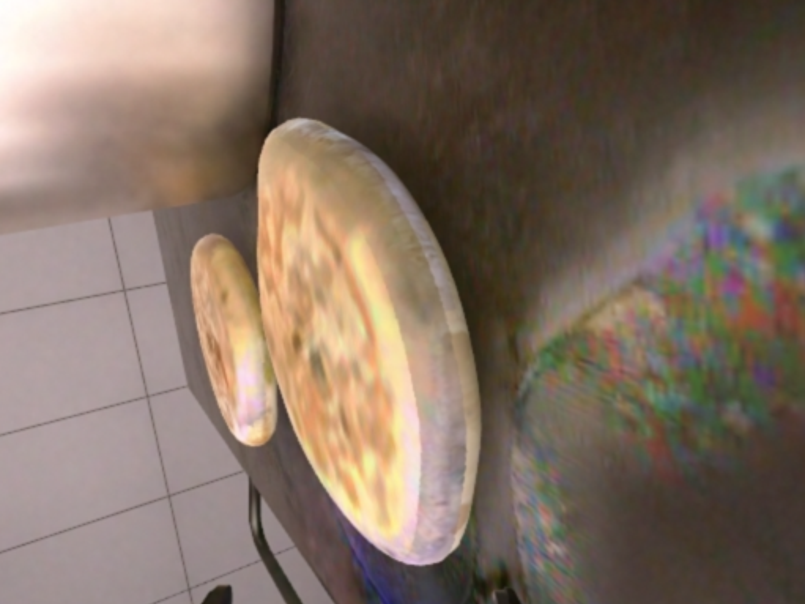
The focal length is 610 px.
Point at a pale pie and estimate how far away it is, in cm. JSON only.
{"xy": [378, 349], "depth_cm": 13.9}
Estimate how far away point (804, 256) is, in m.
0.076
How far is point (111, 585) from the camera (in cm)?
166.5
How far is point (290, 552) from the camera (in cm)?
190.3
